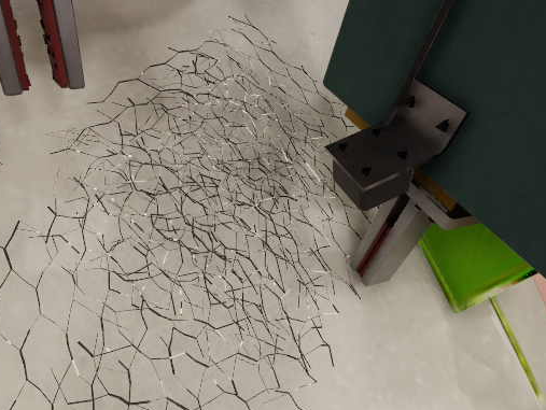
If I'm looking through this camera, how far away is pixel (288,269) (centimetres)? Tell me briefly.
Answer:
21.4 centimeters or so.
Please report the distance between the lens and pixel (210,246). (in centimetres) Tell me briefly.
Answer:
Close to 19.9 centimeters.
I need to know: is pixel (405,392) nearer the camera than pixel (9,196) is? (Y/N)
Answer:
N.
